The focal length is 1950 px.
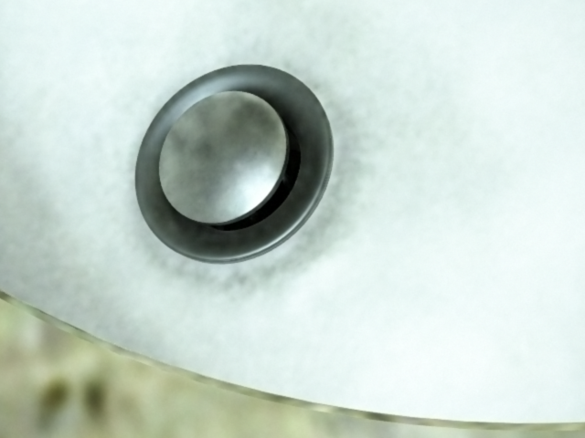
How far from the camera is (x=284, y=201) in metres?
0.504

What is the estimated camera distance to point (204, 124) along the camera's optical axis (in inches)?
20.01

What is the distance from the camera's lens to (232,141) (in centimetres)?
50.2

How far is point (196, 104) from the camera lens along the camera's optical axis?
1.682 feet

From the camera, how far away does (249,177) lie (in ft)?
1.633

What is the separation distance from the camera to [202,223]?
0.501 metres

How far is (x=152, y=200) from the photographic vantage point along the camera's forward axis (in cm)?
51.5

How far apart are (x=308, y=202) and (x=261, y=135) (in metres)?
0.021

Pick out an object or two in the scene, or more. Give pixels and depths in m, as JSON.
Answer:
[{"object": "sink drain stopper", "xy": [240, 149], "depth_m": 0.501}]

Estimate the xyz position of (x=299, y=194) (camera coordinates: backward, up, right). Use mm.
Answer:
(-501, 6, 2)

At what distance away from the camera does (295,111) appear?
510 millimetres

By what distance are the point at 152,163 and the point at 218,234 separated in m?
0.029

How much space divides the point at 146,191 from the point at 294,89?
4.8 cm

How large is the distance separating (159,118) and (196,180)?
2.8 cm

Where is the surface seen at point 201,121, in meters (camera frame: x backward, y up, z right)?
(-0.509, 0.025, -0.024)
